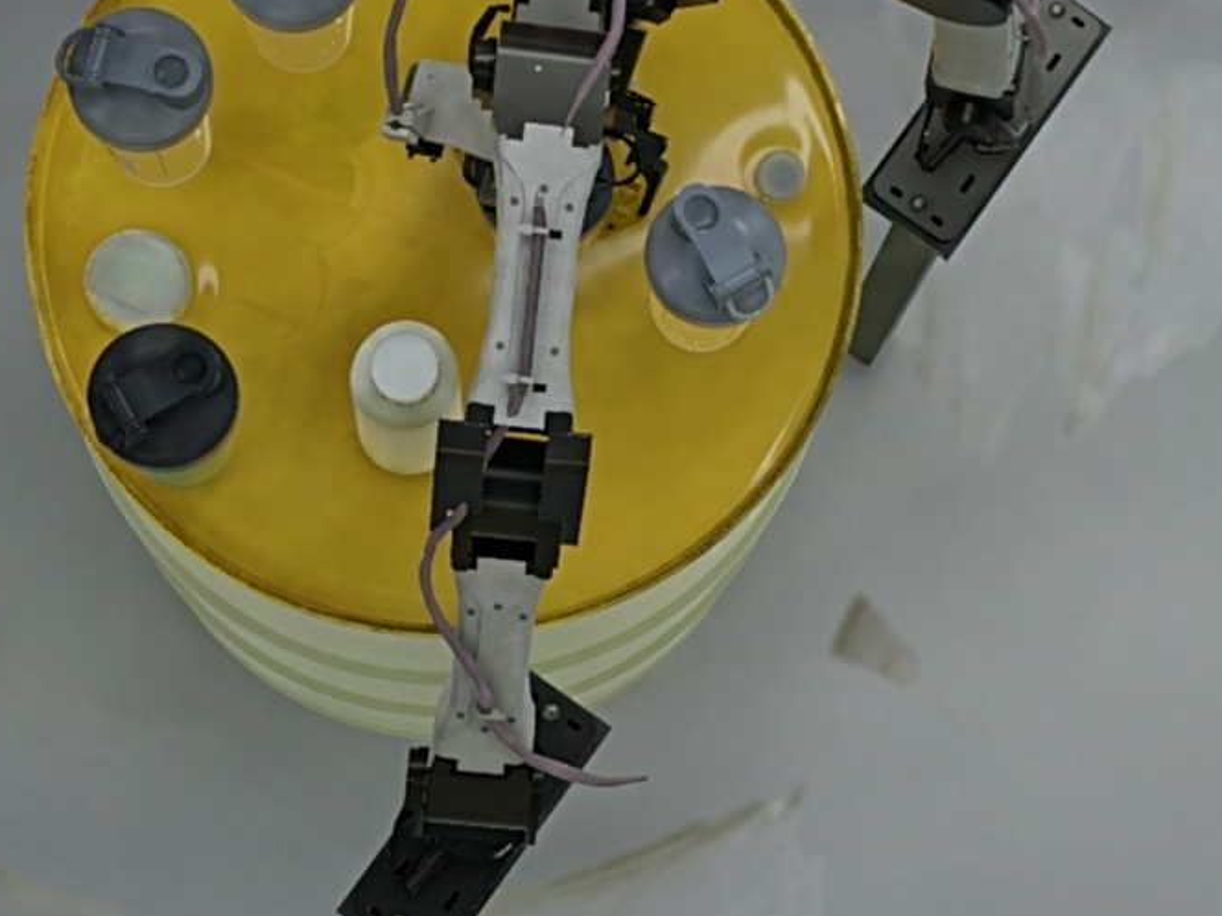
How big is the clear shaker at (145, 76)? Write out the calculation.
True size ≈ 9.4 cm
Endpoints: (75, 112), (206, 47)
Size in the image = √((206 − 75)² + (112 − 47)²) = 146 px
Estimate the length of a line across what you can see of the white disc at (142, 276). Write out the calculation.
True size ≈ 7.2 cm
Endpoints: (85, 288), (189, 268)
Size in the image = √((189 − 85)² + (288 − 268)²) = 106 px
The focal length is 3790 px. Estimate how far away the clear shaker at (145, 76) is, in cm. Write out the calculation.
Distance = focal length × true size / size in the image = 3790 × 9.4 / 146 = 244.0 cm
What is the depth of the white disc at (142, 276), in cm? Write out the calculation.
Distance = focal length × true size / size in the image = 3790 × 7.2 / 106 = 257.4 cm
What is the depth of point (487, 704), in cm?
238.5
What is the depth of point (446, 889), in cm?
257.4
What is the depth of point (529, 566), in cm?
231.4
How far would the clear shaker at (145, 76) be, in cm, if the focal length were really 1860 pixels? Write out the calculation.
Distance = focal length × true size / size in the image = 1860 × 9.4 / 146 = 119.8 cm
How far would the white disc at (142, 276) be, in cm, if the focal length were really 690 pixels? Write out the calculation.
Distance = focal length × true size / size in the image = 690 × 7.2 / 106 = 46.9 cm
